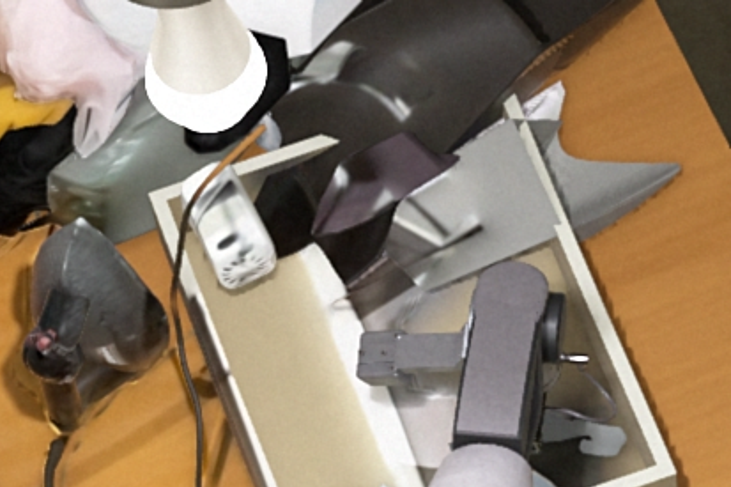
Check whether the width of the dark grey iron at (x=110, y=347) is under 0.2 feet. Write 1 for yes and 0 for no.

0

